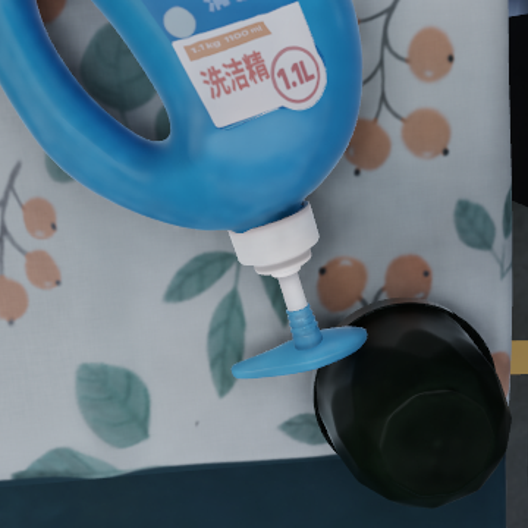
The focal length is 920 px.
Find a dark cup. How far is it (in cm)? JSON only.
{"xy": [434, 407], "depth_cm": 35.6}
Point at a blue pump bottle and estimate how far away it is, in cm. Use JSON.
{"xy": [270, 144], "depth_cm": 33.7}
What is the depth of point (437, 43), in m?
0.396
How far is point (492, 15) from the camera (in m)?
0.395
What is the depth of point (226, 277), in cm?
41.3
